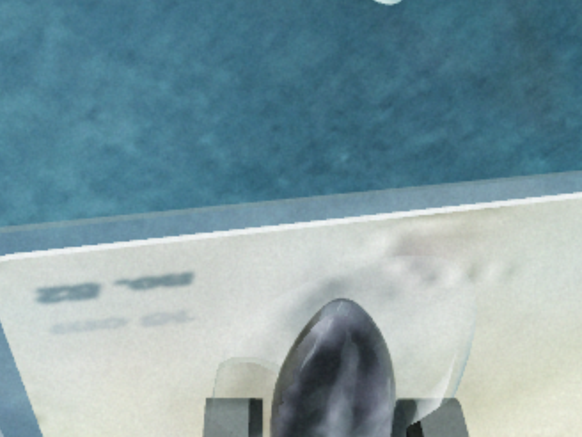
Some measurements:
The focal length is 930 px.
I'd like the distance from the camera to the spot at pixel (x=559, y=320). No need to be exact. Reply in plain English.
About 11 cm from the camera.
Camera-to-spot at pixel (x=426, y=162) range? No need to be exact. Reply in plain English.
Roughly 41 cm from the viewpoint.
Report the depth value at the spot at pixel (x=428, y=22). No need to be exact. Reply in plain English.
It's roughly 36 cm from the lens.
what's the real distance the spot at pixel (x=416, y=212) to the spot at pixel (x=570, y=107)
No need to be exact. Reply in plain English.
It comes to 32 cm.
From where this photo was taken, how far away is the spot at pixel (x=75, y=183)? No need to be exact. Reply in plain English.
Looks like 42 cm.
How far is the spot at pixel (x=559, y=320) to the spot at pixel (x=426, y=162)? No need to be exact. Reply in plain English.
approx 31 cm
